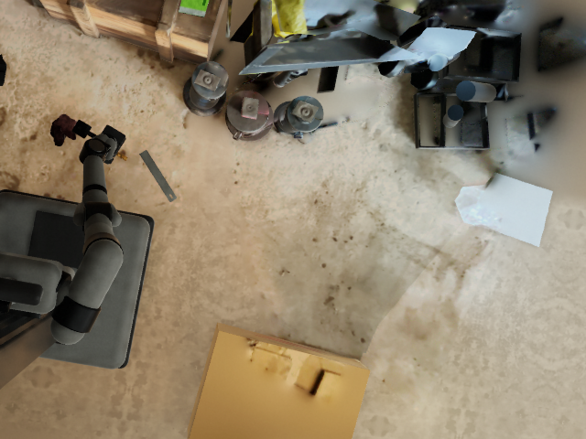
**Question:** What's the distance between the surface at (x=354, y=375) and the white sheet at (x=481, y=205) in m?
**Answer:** 0.74 m

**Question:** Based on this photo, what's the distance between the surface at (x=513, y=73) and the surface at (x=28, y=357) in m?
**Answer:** 1.85 m

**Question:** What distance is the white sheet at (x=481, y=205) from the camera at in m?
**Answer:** 2.95 m

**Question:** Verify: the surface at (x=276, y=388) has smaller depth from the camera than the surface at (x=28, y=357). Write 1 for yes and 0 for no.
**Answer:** 0

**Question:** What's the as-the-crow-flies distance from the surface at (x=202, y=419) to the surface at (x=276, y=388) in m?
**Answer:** 0.24 m

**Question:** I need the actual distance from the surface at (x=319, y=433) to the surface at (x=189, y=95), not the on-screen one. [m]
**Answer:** 1.15 m

